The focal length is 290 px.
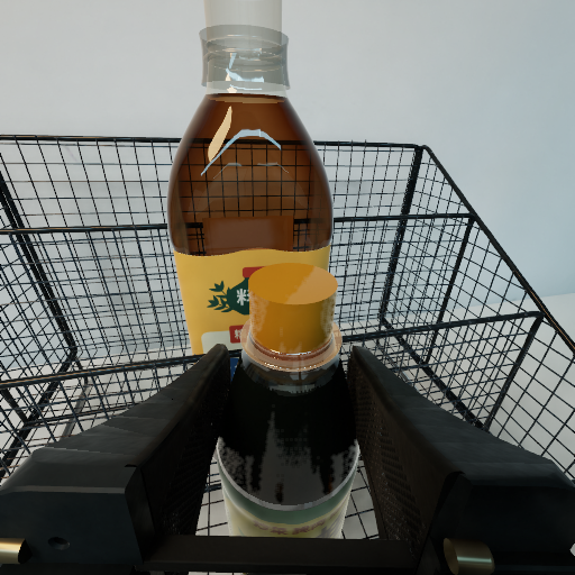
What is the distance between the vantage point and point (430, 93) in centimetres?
29.4

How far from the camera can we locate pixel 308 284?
0.079 metres

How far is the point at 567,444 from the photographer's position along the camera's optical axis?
0.866ft

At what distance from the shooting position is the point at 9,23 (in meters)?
0.204

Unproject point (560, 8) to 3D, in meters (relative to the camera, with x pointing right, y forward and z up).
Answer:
(0.272, 0.284, 0.278)

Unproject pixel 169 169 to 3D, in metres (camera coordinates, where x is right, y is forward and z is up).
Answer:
(-0.113, 0.271, 0.113)

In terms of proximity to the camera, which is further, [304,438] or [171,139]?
[171,139]

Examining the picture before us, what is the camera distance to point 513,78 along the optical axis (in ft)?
1.004

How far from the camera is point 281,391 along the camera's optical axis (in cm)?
8.0

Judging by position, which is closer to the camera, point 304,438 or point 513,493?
point 513,493

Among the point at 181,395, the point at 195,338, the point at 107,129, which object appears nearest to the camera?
the point at 181,395

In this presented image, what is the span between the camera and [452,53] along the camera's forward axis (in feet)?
0.920

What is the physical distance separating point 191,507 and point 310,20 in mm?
333

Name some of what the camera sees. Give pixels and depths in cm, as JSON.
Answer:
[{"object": "black wire rack", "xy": [65, 375], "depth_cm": 12.2}, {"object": "dark seasoning bottle", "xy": [302, 394], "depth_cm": 8.0}]

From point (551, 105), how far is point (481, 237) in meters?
0.162

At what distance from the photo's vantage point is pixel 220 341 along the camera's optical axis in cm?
14.3

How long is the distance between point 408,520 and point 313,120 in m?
0.306

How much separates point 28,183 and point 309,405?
1.034ft
